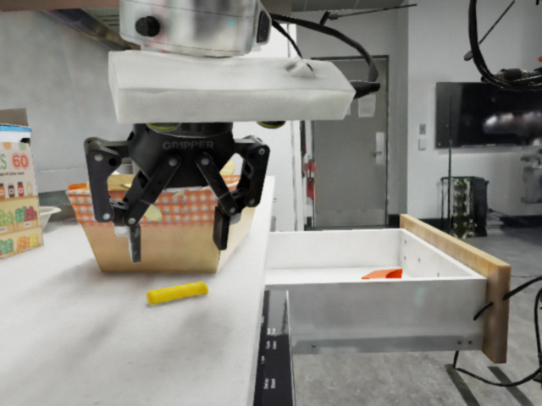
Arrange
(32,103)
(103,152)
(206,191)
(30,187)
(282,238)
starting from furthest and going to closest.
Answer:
(32,103), (282,238), (30,187), (206,191), (103,152)

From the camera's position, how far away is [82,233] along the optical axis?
70.4 cm

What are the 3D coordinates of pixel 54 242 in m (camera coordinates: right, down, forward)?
(-0.351, 0.064, 0.640)

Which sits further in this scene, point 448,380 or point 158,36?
point 448,380

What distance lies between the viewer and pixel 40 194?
1002mm

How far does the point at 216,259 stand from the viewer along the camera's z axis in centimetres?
43.7

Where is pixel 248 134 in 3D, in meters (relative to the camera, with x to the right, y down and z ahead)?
(-0.129, -0.396, 2.262)

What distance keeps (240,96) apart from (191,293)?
0.226 m

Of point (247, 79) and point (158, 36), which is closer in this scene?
point (247, 79)

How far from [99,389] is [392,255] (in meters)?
0.854

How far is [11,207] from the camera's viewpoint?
0.553m

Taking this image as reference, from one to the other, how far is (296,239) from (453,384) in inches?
47.57

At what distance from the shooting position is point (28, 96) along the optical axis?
1.046 m

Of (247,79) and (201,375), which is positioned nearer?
(247,79)

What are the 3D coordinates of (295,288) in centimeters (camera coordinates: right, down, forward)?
(3.7, 13.2, 60.5)

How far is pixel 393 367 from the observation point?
1824 mm

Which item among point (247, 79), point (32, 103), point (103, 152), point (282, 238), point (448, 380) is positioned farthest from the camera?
point (448, 380)

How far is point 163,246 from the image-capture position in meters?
0.440

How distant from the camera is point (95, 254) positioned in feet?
1.488

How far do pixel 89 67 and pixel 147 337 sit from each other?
1363 millimetres

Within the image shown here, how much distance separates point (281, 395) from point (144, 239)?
0.224 meters

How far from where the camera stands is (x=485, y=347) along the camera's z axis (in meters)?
0.608

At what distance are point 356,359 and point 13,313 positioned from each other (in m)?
1.809
